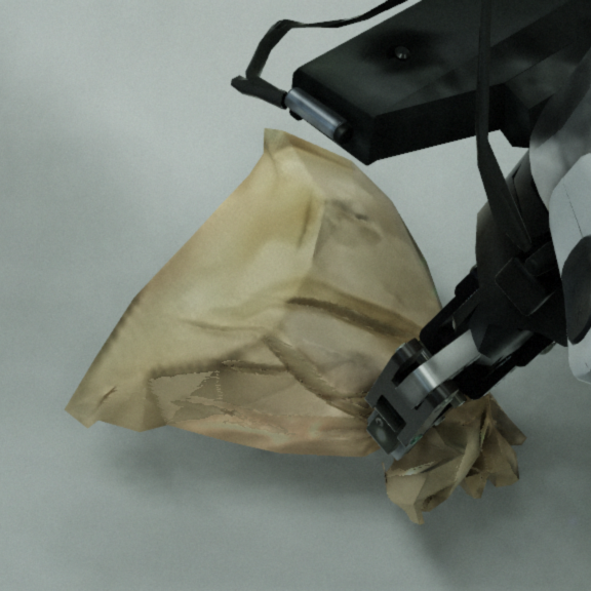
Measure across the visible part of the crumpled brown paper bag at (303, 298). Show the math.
Real span: about 12.9 cm
Edges: (215, 437), (377, 185)
Span in the image = sqrt((377 - 215)^2 + (437 - 185)^2) = 300 px
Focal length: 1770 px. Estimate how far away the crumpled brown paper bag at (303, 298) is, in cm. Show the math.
Depth = focal length * real span / span in the image = 1770 * 12.9 / 300 = 76.1 cm
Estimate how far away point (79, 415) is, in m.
0.745
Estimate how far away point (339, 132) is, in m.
0.575
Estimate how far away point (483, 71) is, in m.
0.567
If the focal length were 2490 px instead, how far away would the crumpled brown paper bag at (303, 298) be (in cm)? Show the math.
Depth = focal length * real span / span in the image = 2490 * 12.9 / 300 = 107.1 cm
